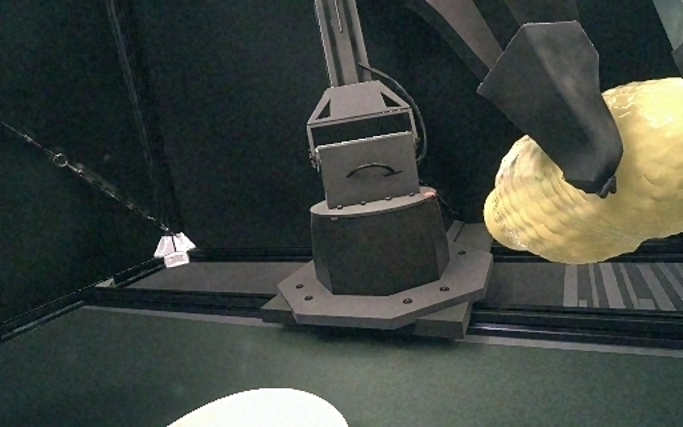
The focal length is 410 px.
The 3D distance between the surface at (470, 248) and the surface at (276, 391) comes to 265 mm.
Between the surface at (579, 120) and the surface at (410, 342), the greater distance from the camera belongs to the surface at (410, 342).
The surface at (259, 220) is at a depth of 681 mm.
The surface at (519, 155) is at a depth of 105 mm.
In camera coordinates, the surface at (470, 248) has a depth of 434 mm.
Depth comparison of the surface at (276, 391) and the surface at (540, 3): the farther is the surface at (276, 391).
A straight line from the surface at (259, 220) to the surface at (579, 120) would be 636 mm long.
